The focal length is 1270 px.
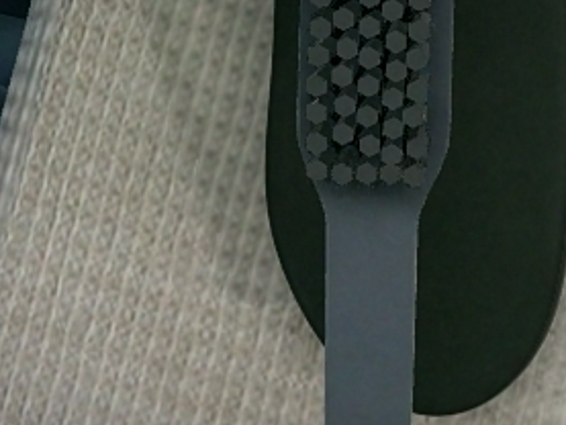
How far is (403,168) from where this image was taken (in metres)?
0.306

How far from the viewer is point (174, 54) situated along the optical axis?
50.4cm

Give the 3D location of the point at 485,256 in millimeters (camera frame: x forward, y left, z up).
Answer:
(433, -70, -15)

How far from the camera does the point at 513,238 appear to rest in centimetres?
43.0

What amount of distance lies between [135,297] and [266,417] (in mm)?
69

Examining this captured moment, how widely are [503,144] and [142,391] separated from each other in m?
0.172

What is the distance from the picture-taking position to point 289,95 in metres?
0.447

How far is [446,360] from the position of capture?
0.442m

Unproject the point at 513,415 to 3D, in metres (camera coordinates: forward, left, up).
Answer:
(0.478, -0.088, -0.078)

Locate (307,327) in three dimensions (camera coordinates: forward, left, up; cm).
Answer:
(49.0, -1.0, -4.4)

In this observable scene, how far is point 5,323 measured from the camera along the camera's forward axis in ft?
1.650

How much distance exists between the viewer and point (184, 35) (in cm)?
50.4

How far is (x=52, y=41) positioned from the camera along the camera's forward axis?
1.672ft

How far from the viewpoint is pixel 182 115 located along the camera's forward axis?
1.646 feet
